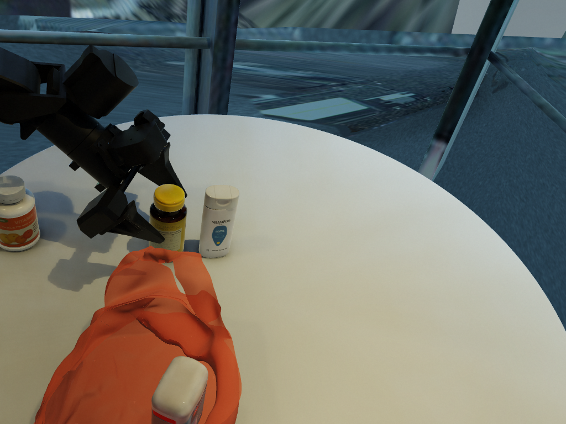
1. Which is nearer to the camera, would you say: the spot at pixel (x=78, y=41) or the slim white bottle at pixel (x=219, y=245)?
That would be the slim white bottle at pixel (x=219, y=245).
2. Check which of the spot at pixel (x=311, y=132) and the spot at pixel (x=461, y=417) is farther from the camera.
The spot at pixel (x=311, y=132) is further away.
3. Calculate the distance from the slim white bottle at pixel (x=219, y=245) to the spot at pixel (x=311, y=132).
Approximately 400 millimetres.
